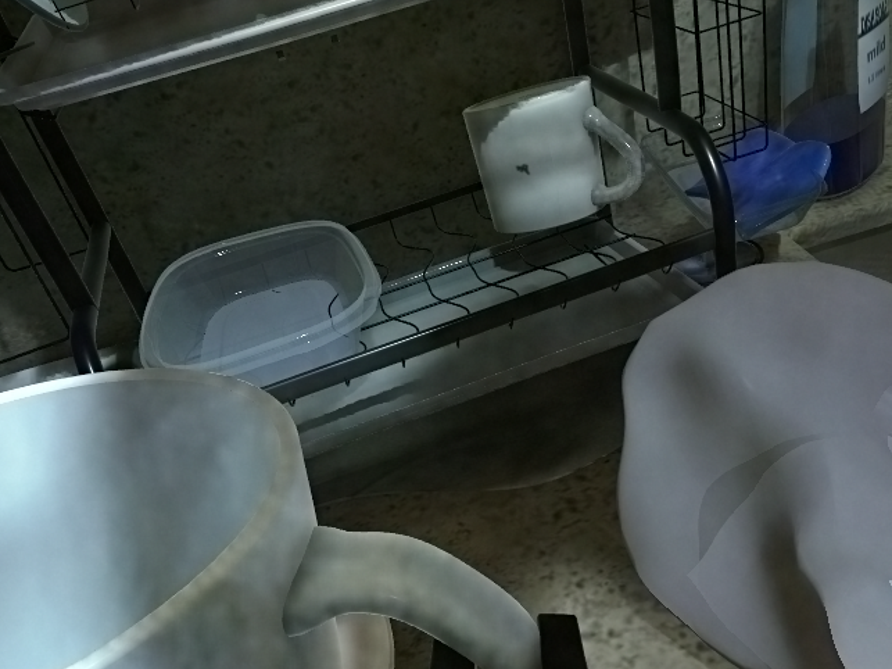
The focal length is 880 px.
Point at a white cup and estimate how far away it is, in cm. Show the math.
Position in the image: (525, 142)
Opposite edges: (480, 174), (625, 133)
Span in the image = √((625 - 480)² + (174 - 133)²) = 151 px
Real span ≈ 11.3 cm
Distance = focal length · real span / span in the image = 880 · 11.3 / 151 = 65.9 cm
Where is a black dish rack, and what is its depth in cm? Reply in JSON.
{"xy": [673, 157], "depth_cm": 76.2}
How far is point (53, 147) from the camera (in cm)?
63.5
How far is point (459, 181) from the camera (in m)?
0.79
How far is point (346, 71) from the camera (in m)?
0.72
